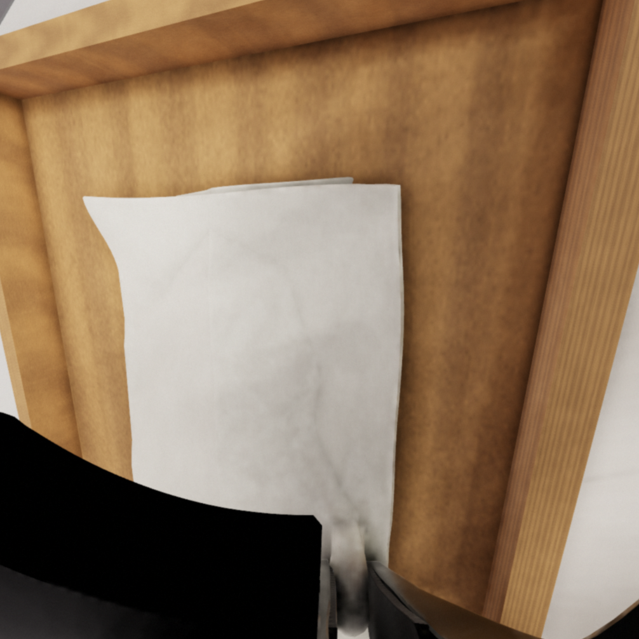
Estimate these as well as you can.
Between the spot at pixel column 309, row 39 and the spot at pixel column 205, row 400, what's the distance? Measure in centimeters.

10.1 centimeters.

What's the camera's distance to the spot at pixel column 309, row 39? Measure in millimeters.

78 millimeters.

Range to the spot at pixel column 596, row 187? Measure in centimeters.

5.3 centimeters.

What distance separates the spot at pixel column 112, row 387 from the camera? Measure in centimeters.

13.9 centimeters.

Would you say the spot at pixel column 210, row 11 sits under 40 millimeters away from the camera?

No.

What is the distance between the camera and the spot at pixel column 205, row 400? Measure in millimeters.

104 millimeters.

